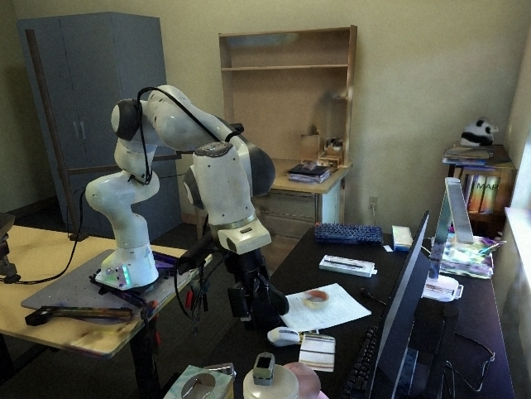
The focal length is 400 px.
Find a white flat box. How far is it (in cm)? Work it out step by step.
Position in the image: (357, 271)
Edge pixels: (320, 261), (377, 271)
Span in pixels = √((377 − 320)² + (271 − 261)²) = 58 px
True span ≈ 22.6 cm
Distance from the camera = focal length × true span / span in pixels = 400 × 22.6 / 58 = 155.9 cm
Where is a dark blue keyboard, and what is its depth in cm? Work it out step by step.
Position in the image: (353, 231)
Edge pixels: (314, 231), (382, 235)
Span in pixels = √((382 − 314)² + (235 − 231)²) = 68 px
True span ≈ 31.7 cm
Distance from the camera = focal length × true span / span in pixels = 400 × 31.7 / 68 = 186.5 cm
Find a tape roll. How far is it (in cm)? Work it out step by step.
Position in the image: (317, 305)
Edge pixels: (303, 299), (329, 299)
Span in pixels = 329 − 303 = 26 px
True span ≈ 8.7 cm
Distance from the camera = focal length × true span / span in pixels = 400 × 8.7 / 26 = 133.8 cm
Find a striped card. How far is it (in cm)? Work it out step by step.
Position in the image: (310, 353)
Edge pixels: (300, 349), (334, 354)
Span in pixels = √((334 − 300)² + (354 − 349)²) = 34 px
True span ≈ 9.9 cm
Distance from the camera = focal length × true span / span in pixels = 400 × 9.9 / 34 = 116.5 cm
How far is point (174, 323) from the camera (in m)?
2.536
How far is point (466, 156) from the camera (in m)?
2.192
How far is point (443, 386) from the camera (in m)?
1.038
